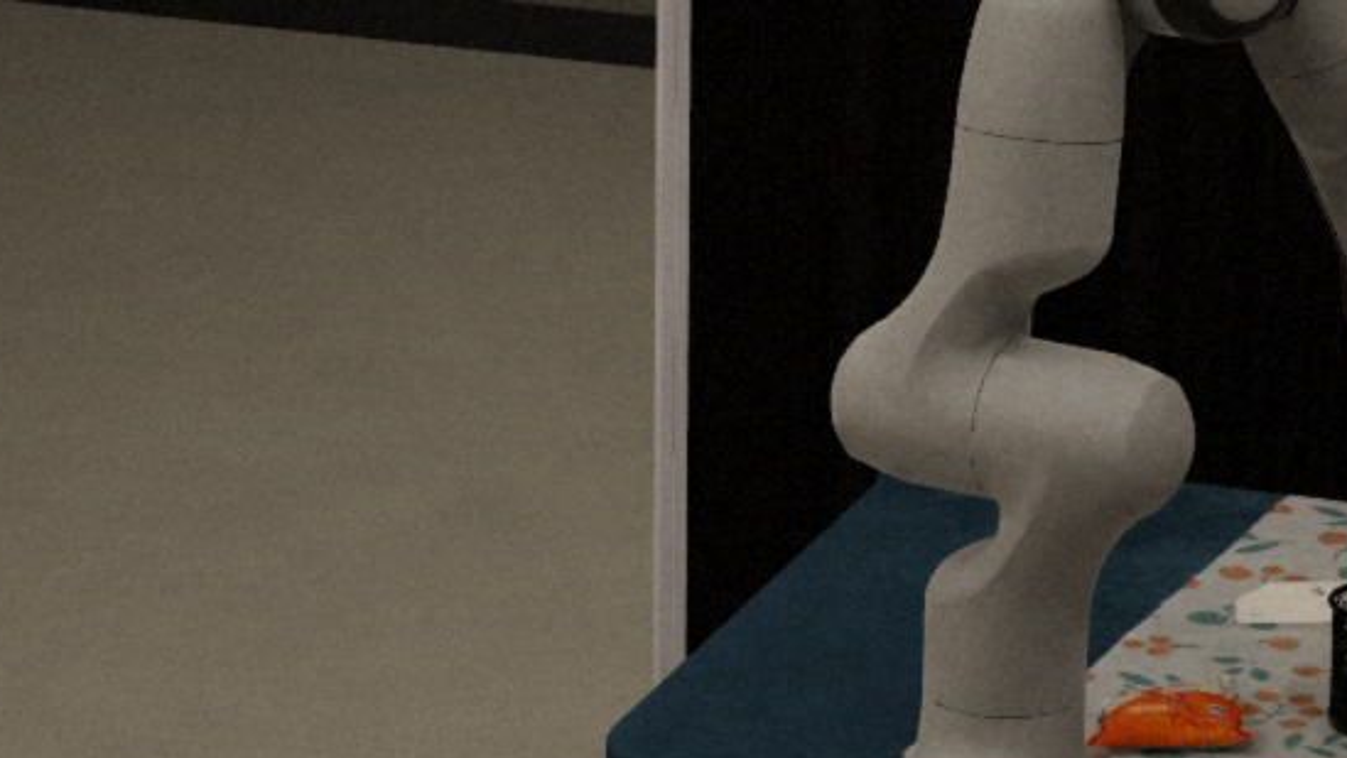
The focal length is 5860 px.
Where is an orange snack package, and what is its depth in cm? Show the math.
Location: (1151, 722)
Edge pixels: (1099, 720), (1240, 706)
Size in the image = sqrt((1240 - 1099)**2 + (720 - 706)**2) = 142 px
Actual size ~ 10.8 cm
Depth = focal length * actual size / size in the image = 5860 * 10.8 / 142 = 445.7 cm
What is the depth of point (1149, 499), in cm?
384.0
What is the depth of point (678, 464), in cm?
514.9
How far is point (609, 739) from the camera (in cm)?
428.1
